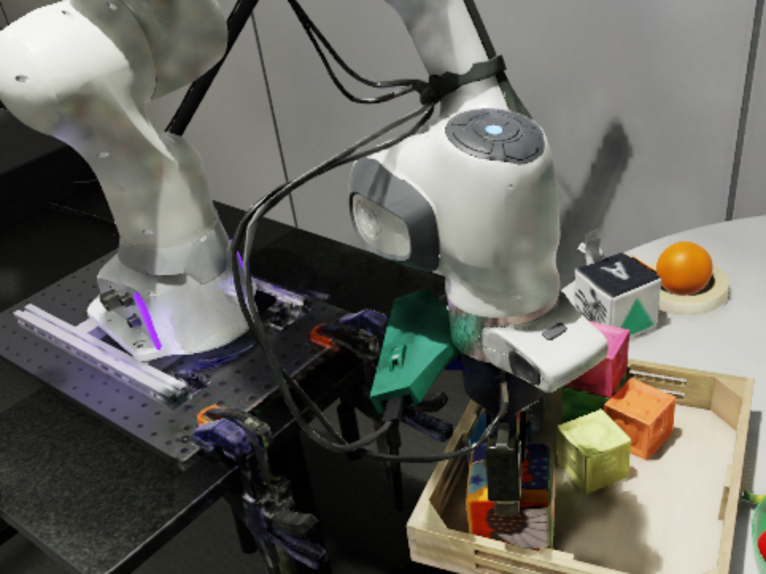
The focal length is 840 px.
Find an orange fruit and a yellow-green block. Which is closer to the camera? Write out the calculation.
Orange fruit: pixel (688, 258), depth ≈ 106.1 cm
Yellow-green block: pixel (591, 457), depth ≈ 81.4 cm
Compare the depths: 81.4 < 106.1
Closer: yellow-green block
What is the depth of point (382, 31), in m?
1.832
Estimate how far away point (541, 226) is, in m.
0.581
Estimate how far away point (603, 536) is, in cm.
80.2
